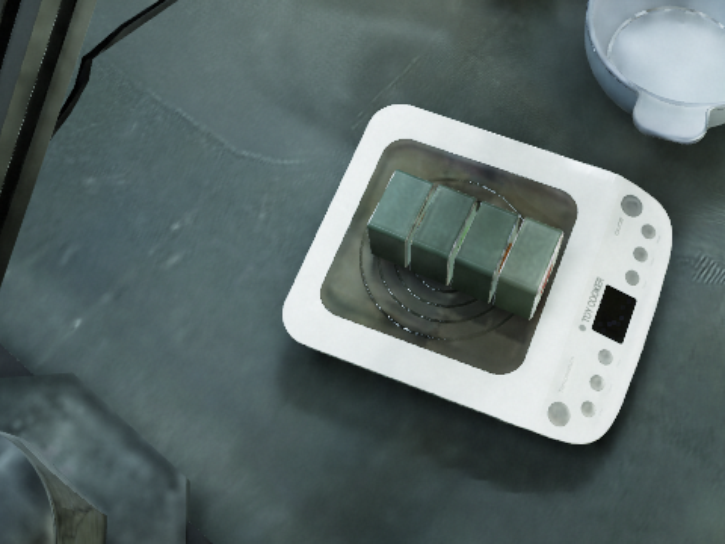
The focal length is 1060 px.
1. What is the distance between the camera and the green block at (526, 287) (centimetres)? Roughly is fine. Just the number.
52
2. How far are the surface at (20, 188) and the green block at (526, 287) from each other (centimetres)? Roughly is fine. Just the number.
27
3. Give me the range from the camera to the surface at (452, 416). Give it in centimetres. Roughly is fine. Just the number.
57
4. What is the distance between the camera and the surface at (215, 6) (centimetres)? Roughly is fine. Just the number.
68
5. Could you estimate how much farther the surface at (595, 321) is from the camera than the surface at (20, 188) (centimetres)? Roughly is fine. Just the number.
23
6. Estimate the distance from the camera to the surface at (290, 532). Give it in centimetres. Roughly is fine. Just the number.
55
